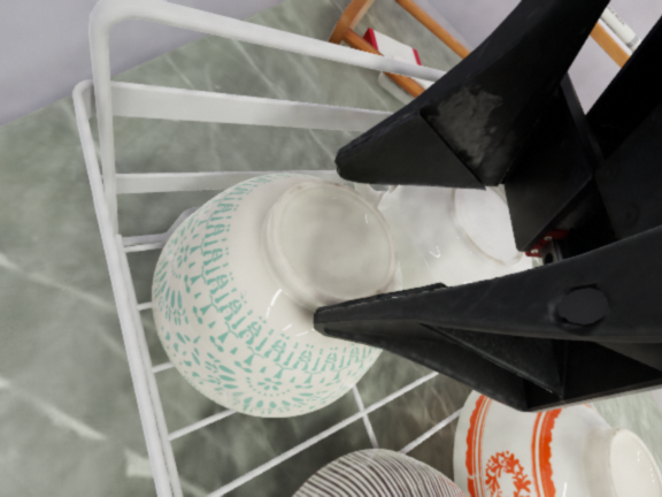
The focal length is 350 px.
| depth of the white wire dish rack located at (148, 101) (cm) | 12.9 |
| straight-line distance the white wire dish rack located at (148, 101) to the green patterned bowl located at (215, 328) (cm) | 8.1 |
| range to pixel (44, 315) (cm) | 18.3 |
| estimated depth of the green patterned bowl located at (215, 328) (cm) | 12.9 |
| farther target (pixel (649, 413), pixel (225, 261)) | pixel (649, 413) |
| sensor-to-pixel (133, 475) distance (cm) | 17.1 |
